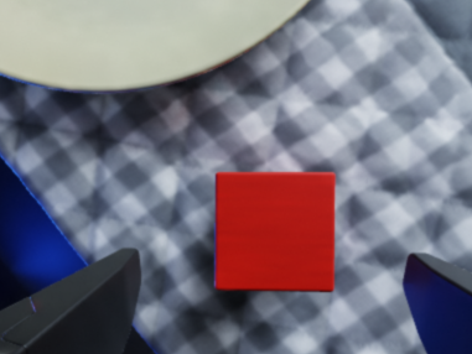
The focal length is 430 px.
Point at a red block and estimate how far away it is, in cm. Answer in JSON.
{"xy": [250, 207], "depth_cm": 11.4}
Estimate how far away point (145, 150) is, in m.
0.172
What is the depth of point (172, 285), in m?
0.172
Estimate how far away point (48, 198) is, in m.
0.174
